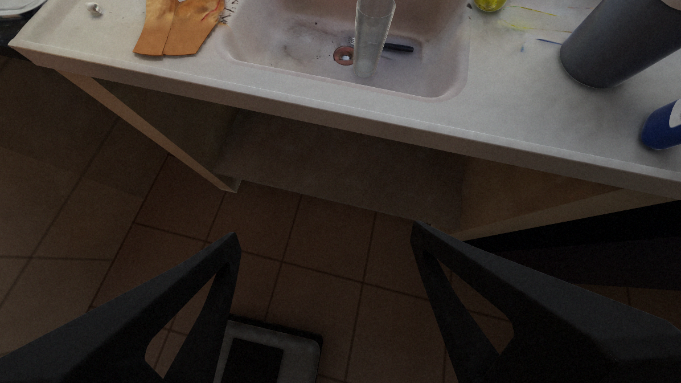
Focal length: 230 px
[request] The clear drinking glass seen at column 373, row 30 sits on which side of the fingers, left or right?
[reply] Right
[request] Let me know the depth of the clear drinking glass seen at column 373, row 30.
[reply] 406 millimeters
